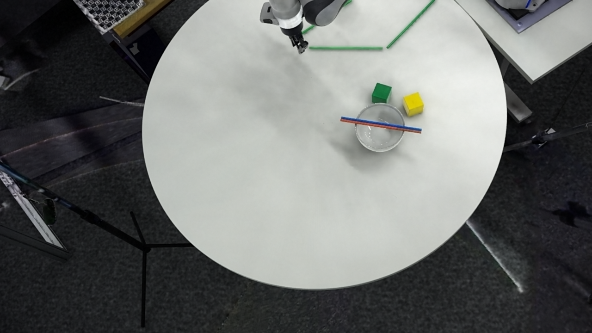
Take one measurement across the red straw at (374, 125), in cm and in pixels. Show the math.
True size ~ 24.5 cm
Endpoints: (340, 120), (421, 132)
Size in the image = sqrt((421 - 340)**2 + (132 - 120)**2) = 82 px
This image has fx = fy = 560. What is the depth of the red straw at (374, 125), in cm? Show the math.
Distance = focal length * true size / size in the image = 560 * 24.5 / 82 = 167.3 cm
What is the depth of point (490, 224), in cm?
237.3
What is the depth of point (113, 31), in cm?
246.5
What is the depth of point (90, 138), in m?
2.786
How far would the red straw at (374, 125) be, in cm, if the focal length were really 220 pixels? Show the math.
Distance = focal length * true size / size in the image = 220 * 24.5 / 82 = 65.7 cm
